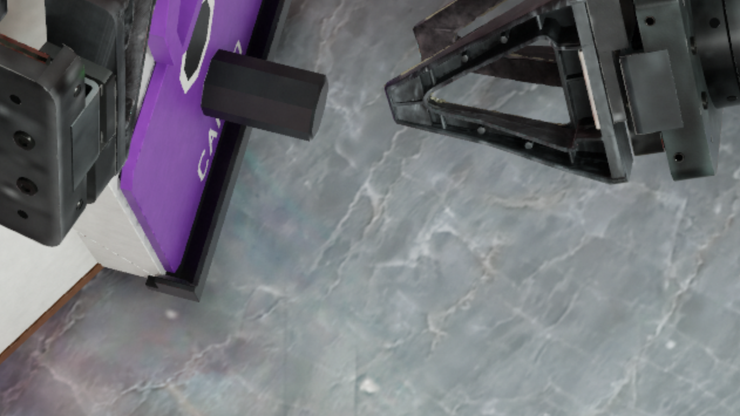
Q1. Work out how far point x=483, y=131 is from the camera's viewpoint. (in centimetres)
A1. 58.8

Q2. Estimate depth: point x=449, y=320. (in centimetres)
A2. 68.5

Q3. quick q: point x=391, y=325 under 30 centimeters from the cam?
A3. No

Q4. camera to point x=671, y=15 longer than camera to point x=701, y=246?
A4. No

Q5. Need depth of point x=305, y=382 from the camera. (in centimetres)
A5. 68.0

